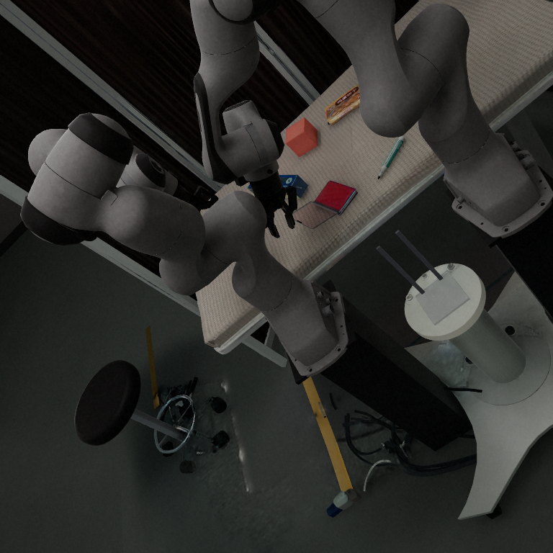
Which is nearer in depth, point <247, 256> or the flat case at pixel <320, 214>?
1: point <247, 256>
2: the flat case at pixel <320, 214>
1
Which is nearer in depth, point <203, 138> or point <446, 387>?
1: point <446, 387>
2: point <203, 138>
2
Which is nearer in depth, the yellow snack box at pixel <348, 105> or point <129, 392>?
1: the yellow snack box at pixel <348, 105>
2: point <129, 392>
1
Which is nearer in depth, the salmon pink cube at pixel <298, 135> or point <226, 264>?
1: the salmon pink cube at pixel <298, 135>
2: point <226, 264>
2
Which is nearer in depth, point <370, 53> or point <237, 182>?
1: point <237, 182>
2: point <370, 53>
2
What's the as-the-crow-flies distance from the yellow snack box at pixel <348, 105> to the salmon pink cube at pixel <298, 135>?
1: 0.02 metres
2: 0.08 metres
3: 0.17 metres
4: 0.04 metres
3
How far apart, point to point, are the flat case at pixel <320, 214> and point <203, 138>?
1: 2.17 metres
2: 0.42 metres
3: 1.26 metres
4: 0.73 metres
2
